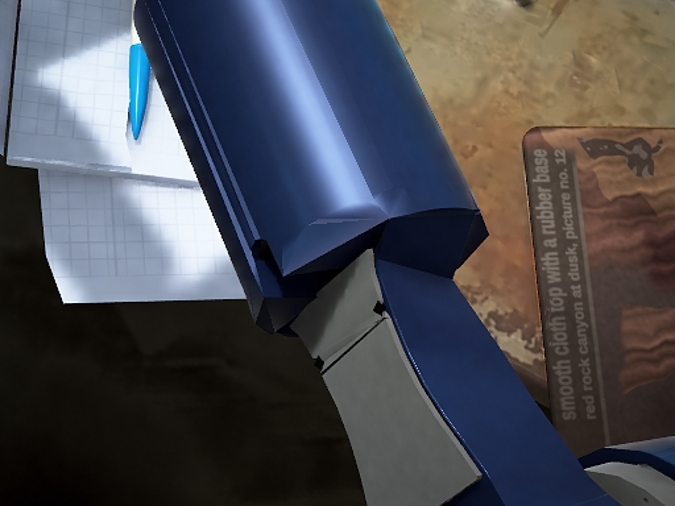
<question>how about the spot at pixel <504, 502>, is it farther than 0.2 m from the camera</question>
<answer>Yes.</answer>
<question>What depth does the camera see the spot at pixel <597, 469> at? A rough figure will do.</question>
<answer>0.29 m.</answer>
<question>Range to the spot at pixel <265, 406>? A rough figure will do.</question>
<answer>1.39 m.</answer>
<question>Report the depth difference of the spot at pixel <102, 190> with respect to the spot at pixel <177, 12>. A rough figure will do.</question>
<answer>0.29 m.</answer>
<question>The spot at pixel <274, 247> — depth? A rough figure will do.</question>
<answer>0.29 m.</answer>
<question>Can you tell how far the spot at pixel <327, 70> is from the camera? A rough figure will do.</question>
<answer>0.30 m.</answer>
